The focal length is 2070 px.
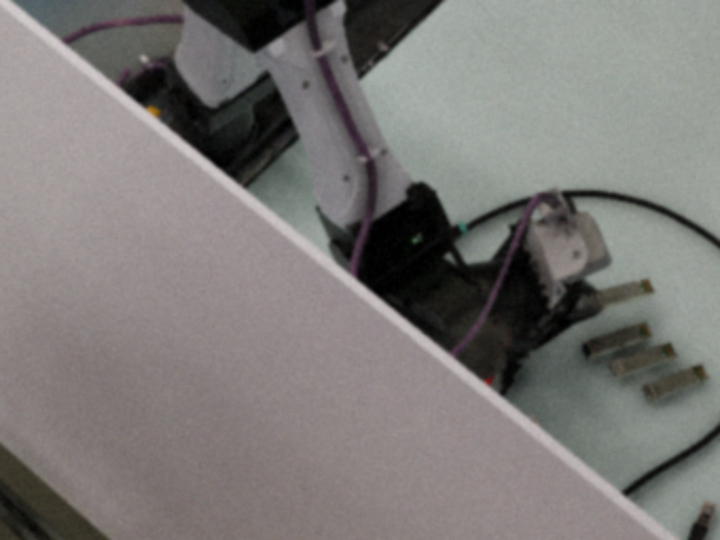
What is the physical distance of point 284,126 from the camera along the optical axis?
6.070ft

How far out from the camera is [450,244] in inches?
62.25

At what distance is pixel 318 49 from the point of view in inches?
56.30

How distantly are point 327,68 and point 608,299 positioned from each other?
0.397 metres

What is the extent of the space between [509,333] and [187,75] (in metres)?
0.345

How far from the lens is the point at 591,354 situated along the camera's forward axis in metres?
1.741

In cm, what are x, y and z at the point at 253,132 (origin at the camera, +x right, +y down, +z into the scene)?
(-9.3, -12.0, 181.2)

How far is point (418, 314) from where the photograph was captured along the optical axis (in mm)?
1555

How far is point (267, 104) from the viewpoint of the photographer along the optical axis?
1.832 meters

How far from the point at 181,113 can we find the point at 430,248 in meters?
0.267

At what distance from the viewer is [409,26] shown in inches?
74.38

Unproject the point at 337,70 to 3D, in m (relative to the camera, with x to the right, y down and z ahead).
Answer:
(-0.016, -0.140, 1.455)

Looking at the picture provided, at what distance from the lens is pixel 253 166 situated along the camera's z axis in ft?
6.026

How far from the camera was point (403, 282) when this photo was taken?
61.61 inches

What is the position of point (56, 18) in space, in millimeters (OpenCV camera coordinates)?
(-278, -231, 1908)
